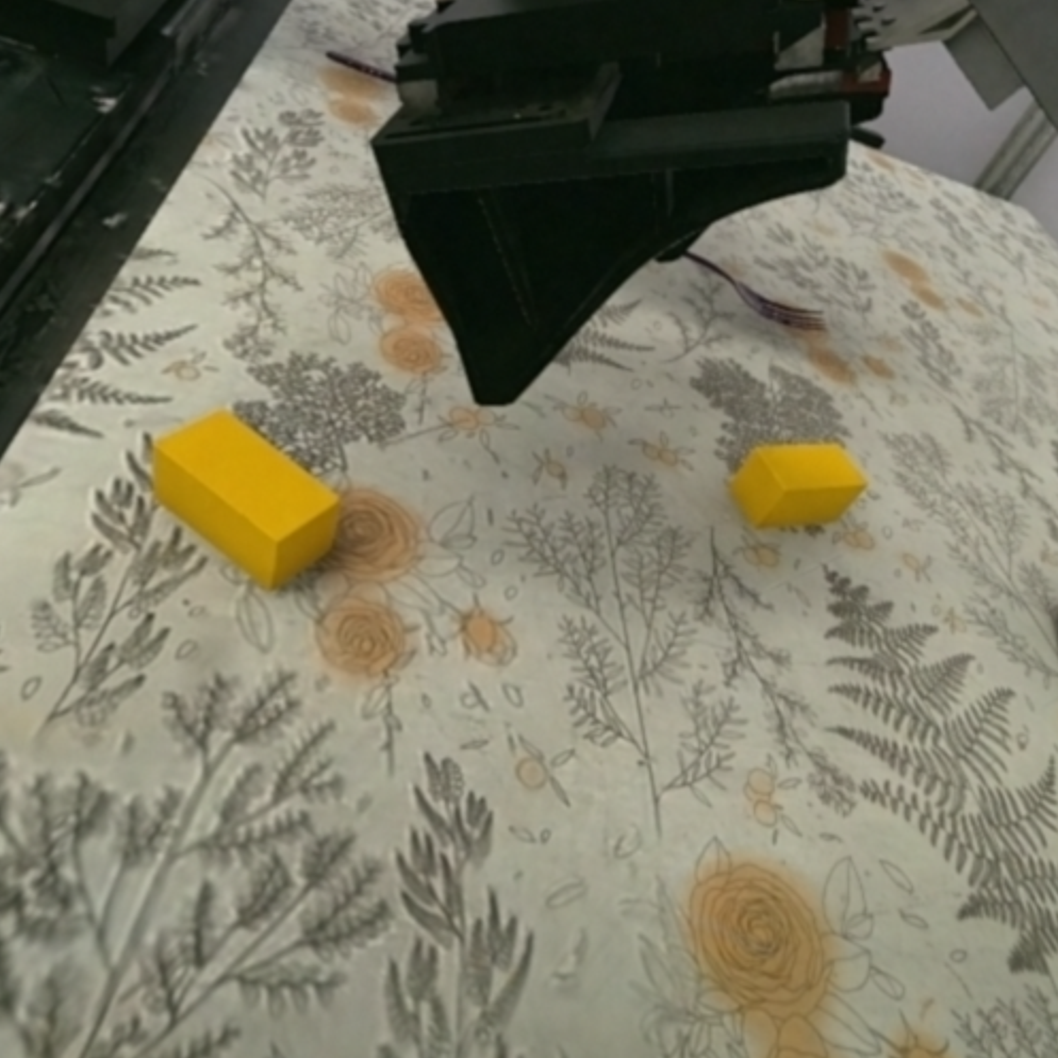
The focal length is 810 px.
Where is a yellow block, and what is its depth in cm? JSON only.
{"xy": [205, 488], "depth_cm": 23.5}
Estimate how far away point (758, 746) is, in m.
0.271
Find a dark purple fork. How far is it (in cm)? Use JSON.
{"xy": [748, 296], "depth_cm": 44.2}
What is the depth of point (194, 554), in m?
0.247
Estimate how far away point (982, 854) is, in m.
0.273
